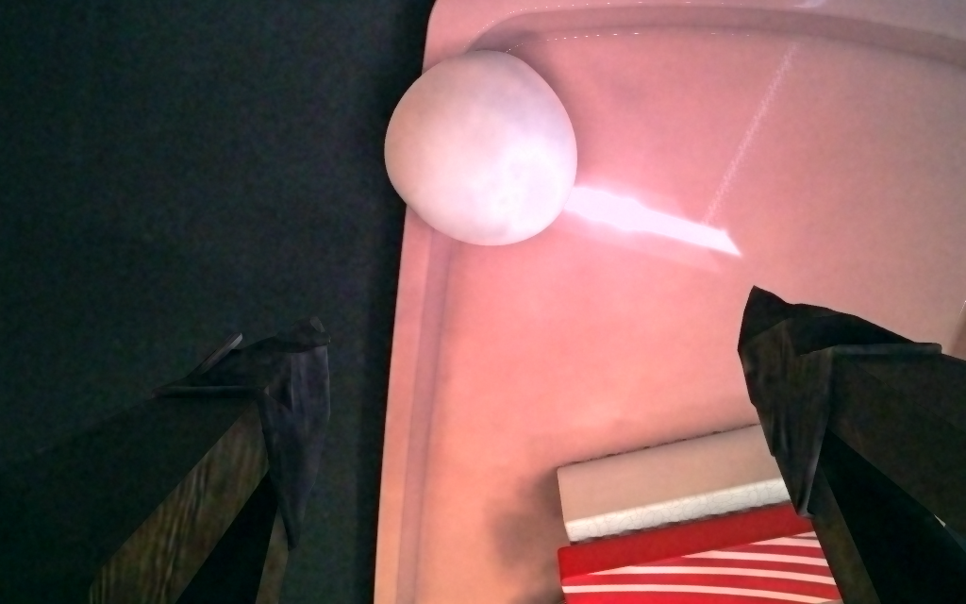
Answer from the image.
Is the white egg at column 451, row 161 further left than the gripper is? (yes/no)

Yes

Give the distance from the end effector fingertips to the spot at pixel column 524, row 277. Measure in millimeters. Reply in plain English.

Straight-line range from the fingertips to the spot at pixel column 524, row 277: 100 millimeters.

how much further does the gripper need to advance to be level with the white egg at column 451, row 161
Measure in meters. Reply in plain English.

Along the gripper's pointing direction, the white egg at column 451, row 161 lies ahead of the fingertips by 0.058 meters.

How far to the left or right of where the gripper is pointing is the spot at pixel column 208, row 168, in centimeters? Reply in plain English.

To line the gripper up with the spot at pixel column 208, row 168, it needs to move 6.4 centimeters left.

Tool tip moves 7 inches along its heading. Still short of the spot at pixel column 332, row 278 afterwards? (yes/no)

No

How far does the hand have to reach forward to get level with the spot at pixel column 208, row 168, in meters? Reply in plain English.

The approach-axis offset between the TCP and the spot at pixel column 208, row 168 is 0.091 meters.

